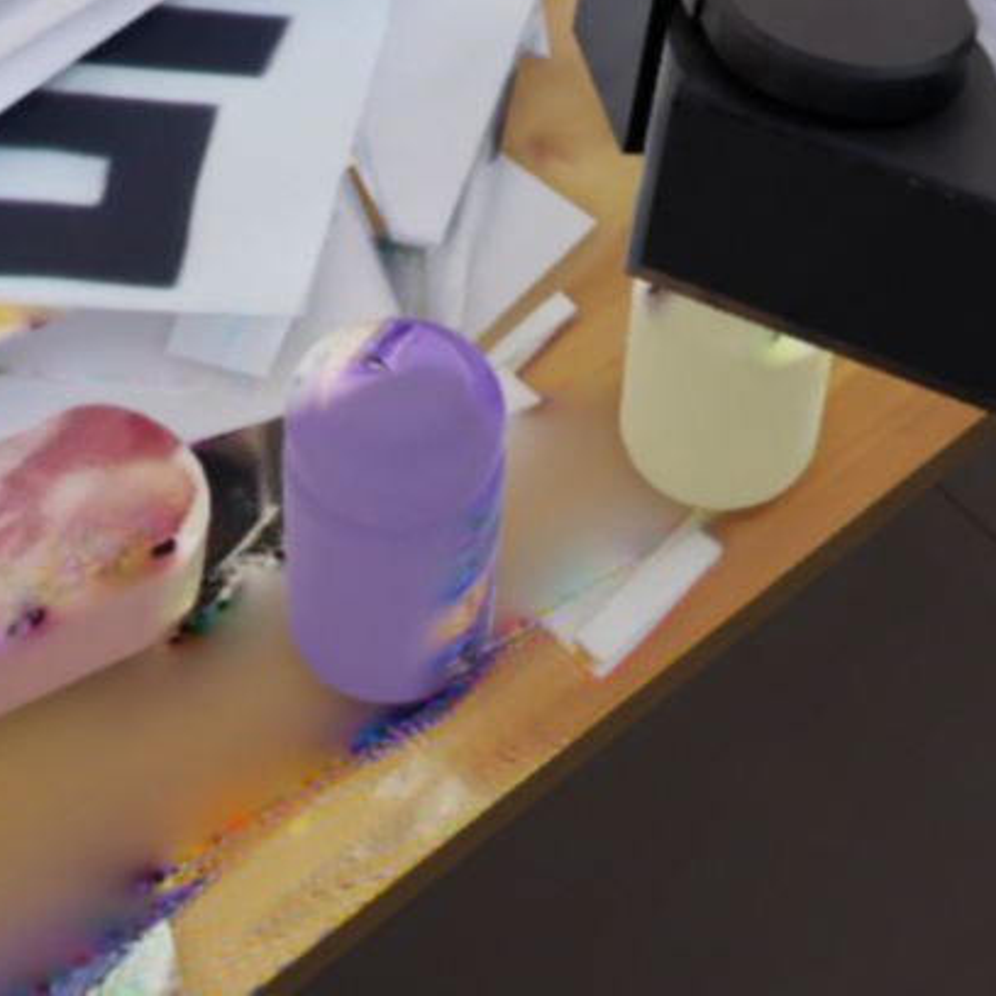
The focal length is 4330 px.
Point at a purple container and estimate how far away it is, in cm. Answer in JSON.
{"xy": [396, 447], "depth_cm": 145.6}
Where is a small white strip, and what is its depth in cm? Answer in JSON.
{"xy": [643, 594], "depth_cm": 160.9}
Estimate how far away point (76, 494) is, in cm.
152.0
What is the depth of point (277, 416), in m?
1.630
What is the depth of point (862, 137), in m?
1.260
